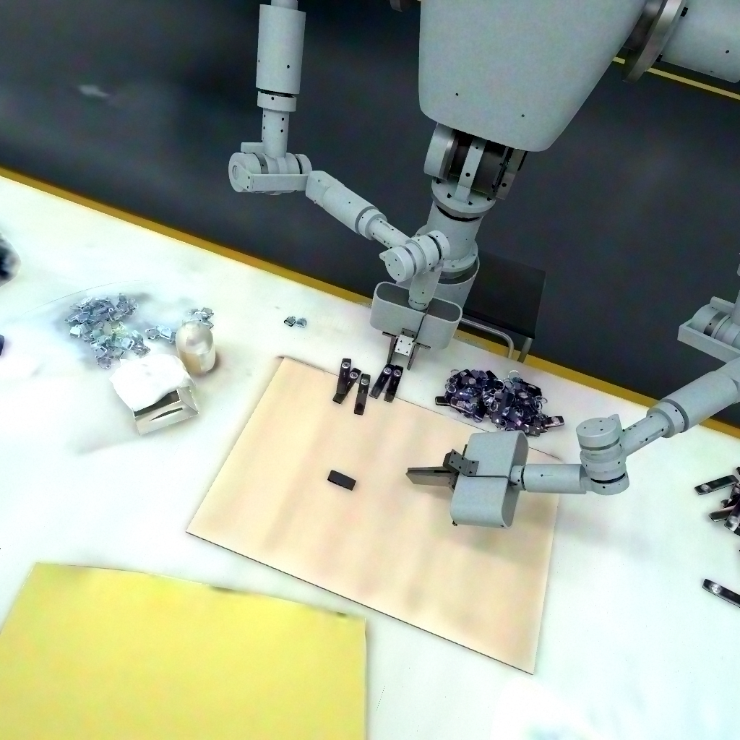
<question>How wide does the hand have to open to take the small open box at (162, 404)?</question>
<answer>About 12.0 cm</answer>
<question>what is distance of the small open box at (162, 404) to the camera</question>
<answer>About 98.1 cm</answer>
